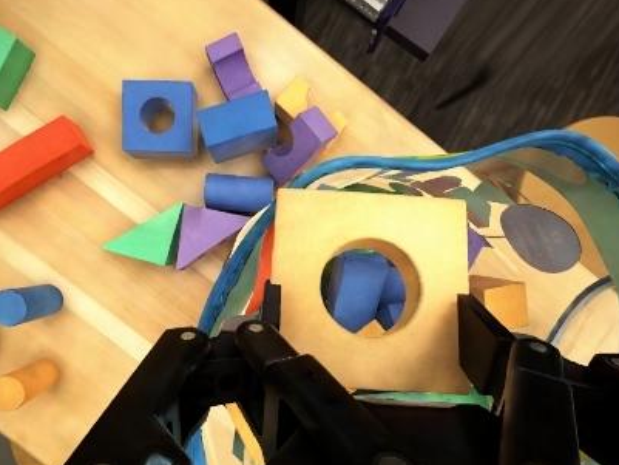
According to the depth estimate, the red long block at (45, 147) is 44.0 cm from the camera.
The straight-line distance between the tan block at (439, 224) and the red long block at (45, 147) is 43.7 cm.
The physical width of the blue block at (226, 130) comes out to 7.3 cm.
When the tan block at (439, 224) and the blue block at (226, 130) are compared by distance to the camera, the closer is the tan block.
